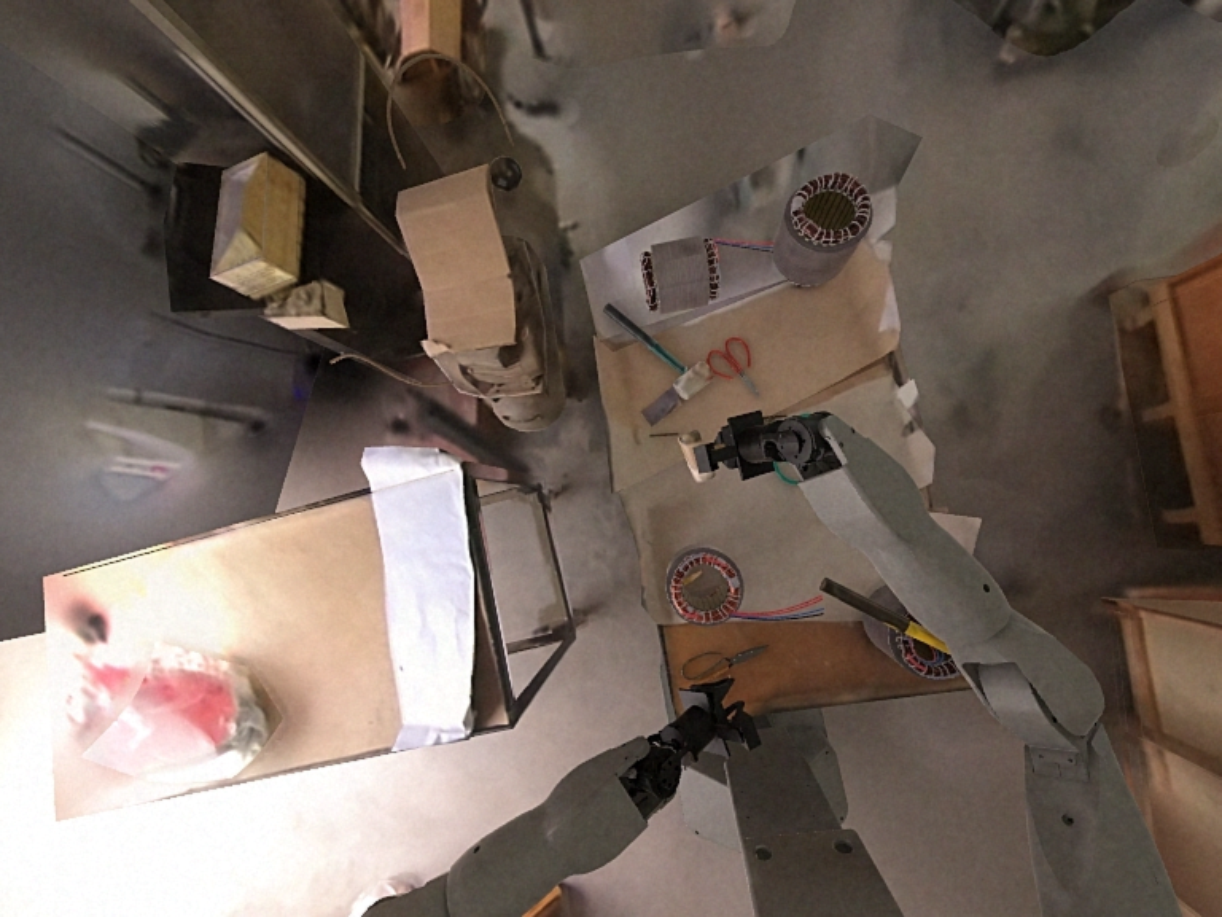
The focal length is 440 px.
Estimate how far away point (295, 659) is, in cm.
109.1
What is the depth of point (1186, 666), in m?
1.299
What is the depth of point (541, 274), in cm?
162.5
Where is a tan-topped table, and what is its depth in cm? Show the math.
Location: (268, 580)
Opposite edges: (229, 525), (280, 776)
Size in pixels = sqrt((280 - 229)^2 + (776 - 525)^2) = 256 px
True size ≈ 62.8 cm
Depth = focal length * true size / size in pixels = 440 * 62.8 / 256 = 107.9 cm
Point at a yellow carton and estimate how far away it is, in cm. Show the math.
Location: (253, 207)
Opposite edges: (252, 292), (257, 156)
Size in pixels = sqrt((257 - 252)^2 + (292 - 156)^2) = 136 px
True size ≈ 34.3 cm
Depth = focal length * true size / size in pixels = 440 * 34.3 / 136 = 111.0 cm
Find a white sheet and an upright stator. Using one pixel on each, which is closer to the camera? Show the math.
White sheet: at (441, 575), depth ≈ 105.0 cm
Upright stator: at (836, 214), depth ≈ 91.9 cm
Compare the depths: 91.9 < 105.0
Answer: upright stator
